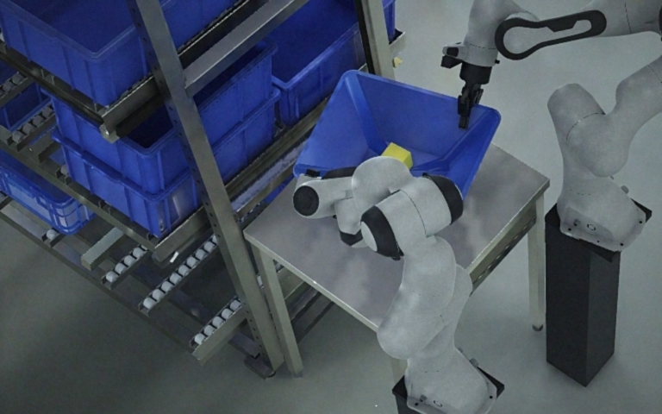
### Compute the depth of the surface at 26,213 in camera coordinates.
17.1ft

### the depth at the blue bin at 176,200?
13.0ft

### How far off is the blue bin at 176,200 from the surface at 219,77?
1.2ft

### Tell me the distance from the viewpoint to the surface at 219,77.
13.5ft

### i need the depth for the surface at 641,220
13.0ft

